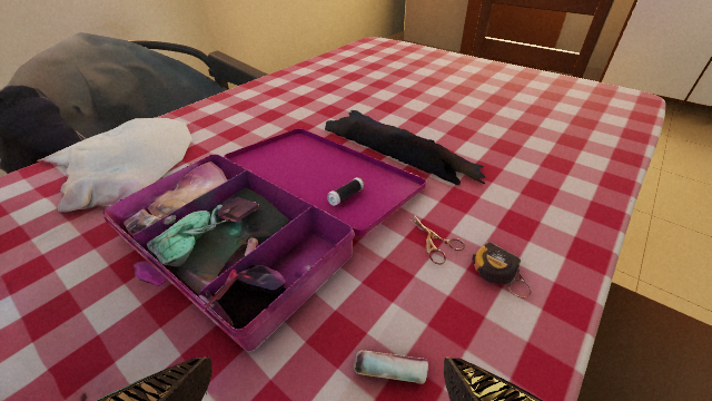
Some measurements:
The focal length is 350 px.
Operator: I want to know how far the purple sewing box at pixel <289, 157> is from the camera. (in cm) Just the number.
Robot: 59.0
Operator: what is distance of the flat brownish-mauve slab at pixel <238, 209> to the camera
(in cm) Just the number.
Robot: 44.8
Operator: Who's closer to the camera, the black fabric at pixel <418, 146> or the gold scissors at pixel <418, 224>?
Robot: gold scissors
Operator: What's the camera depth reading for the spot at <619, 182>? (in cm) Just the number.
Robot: 54.5
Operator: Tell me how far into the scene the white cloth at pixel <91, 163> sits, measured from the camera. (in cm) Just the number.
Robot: 59.2
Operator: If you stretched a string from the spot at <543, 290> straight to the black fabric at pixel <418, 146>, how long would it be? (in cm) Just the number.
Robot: 30.3
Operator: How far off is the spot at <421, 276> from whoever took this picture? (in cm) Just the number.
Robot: 41.3
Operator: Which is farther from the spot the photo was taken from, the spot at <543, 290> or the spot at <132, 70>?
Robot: spot at <132, 70>
